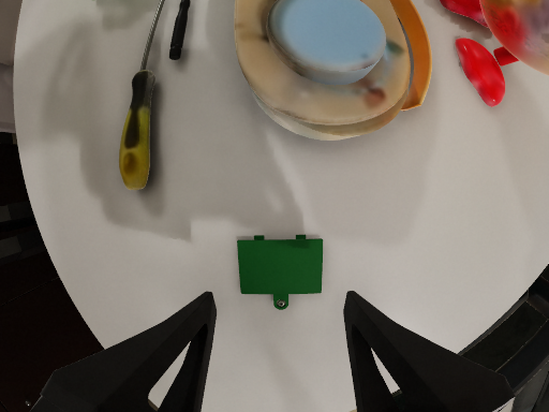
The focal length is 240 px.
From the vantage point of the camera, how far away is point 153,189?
12.8 cm

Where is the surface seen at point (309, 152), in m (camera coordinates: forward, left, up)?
(0.122, -0.018, 0.028)

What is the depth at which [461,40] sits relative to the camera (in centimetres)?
10.2

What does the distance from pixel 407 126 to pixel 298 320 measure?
133 mm

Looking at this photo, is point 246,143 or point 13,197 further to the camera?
point 13,197

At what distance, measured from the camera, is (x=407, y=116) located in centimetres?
11.7

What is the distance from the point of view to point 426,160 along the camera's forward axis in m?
0.12

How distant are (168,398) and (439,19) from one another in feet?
0.88

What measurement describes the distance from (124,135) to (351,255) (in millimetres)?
144

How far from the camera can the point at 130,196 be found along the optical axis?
129 millimetres

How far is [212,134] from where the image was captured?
0.12 meters

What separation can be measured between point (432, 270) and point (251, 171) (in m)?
0.13

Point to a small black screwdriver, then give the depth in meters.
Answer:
(180, 25), 0.108 meters

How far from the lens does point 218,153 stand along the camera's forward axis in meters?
0.12

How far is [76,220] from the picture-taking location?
13.3 centimetres

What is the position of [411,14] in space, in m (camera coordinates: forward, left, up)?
(0.097, -0.086, 0.120)

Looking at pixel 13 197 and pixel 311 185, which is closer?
pixel 311 185

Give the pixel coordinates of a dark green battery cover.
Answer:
(276, 278)
